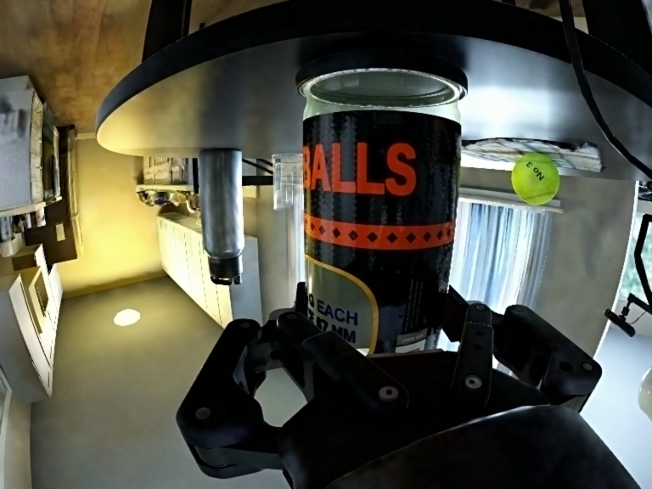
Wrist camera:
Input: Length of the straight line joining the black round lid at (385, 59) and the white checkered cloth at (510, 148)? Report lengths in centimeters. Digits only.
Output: 31.4
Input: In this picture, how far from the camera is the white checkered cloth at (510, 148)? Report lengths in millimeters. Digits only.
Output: 304
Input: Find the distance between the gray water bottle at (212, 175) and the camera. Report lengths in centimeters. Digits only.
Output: 49.2
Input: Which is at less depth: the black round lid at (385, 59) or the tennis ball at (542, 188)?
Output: black round lid
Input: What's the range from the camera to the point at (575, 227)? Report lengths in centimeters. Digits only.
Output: 88.2
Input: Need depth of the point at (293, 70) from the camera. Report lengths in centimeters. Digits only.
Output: 11.8
